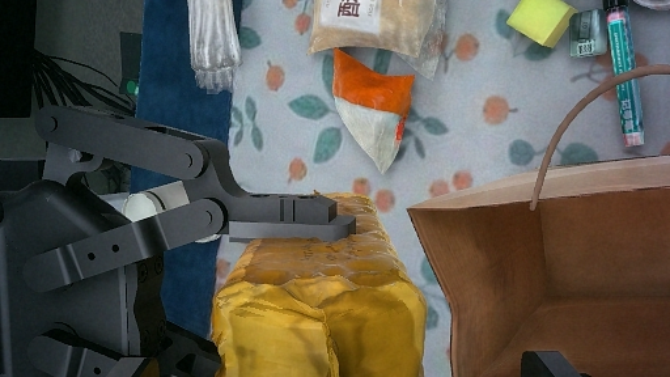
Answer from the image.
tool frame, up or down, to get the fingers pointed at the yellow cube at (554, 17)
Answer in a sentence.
To aim directly at the yellow cube at (554, 17), the end effector must shift, in its own frame, up.
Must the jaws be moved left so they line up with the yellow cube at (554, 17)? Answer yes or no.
no
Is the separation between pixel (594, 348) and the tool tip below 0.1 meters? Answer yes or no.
no
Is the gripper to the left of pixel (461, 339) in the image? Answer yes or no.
yes
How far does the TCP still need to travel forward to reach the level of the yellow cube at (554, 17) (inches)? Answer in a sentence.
The yellow cube at (554, 17) lies ahead of the gripper tips, along the gripper axis, by 15.3 inches.
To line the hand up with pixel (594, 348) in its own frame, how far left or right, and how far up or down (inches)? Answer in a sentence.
To line the gripper up with pixel (594, 348) in its own frame, it should move 5.8 inches to the right and 3.1 inches down.
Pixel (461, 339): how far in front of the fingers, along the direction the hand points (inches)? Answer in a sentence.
The gripper's remaining advance to be level with pixel (461, 339) is 8.2 inches.
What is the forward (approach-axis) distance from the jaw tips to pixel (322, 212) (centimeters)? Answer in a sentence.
In the gripper's forward direction, the gap from the tips to pixel (322, 212) measures 6.7 centimeters.
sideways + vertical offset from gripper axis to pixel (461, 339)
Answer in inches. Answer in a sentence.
The sideways and vertical offset from the gripper's axis to pixel (461, 339) is 2.6 inches to the right and 2.5 inches down.
